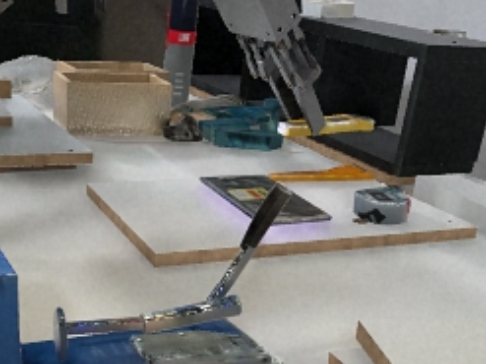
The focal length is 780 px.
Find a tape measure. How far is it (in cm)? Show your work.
Location: (372, 203)
Edge pixels: (354, 205), (411, 205)
Size in the image = 411 − 354 = 57 px
True size ≈ 6.3 cm
Depth = focal length × true size / size in the image = 780 × 6.3 / 57 = 86.2 cm
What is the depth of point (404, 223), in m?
0.889
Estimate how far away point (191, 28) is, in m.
1.393
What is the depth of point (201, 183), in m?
0.961
